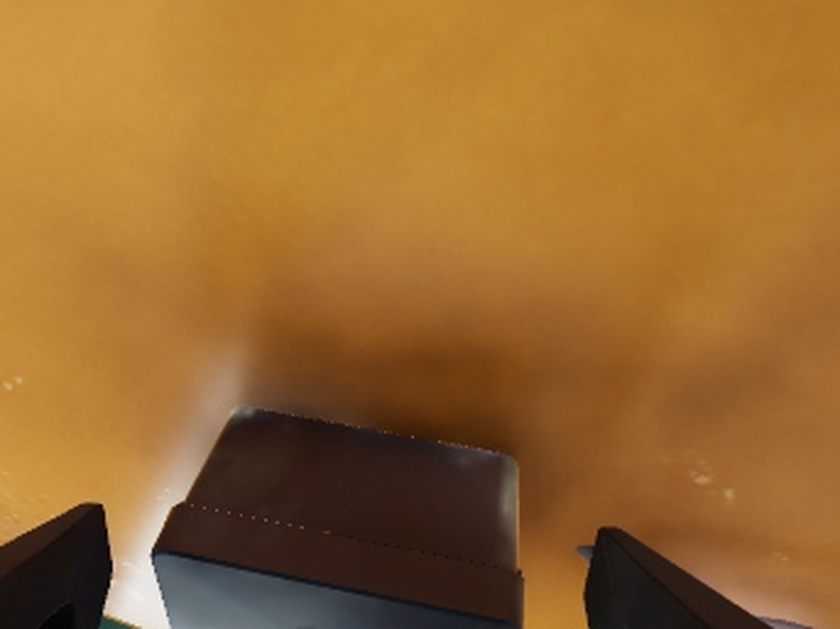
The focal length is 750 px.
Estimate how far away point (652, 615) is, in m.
0.090
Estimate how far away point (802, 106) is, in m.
0.077
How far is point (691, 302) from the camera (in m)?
0.095
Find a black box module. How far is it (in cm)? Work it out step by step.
Position in the image: (300, 576)
Edges: (164, 522), (523, 605)
Apparent size = √((523 − 164)² + (605 − 522)²) = 368 px
Actual size ≈ 5.1 cm
Depth = focal length × actual size ÷ apparent size = 750 × 5.1 ÷ 368 = 10.4 cm
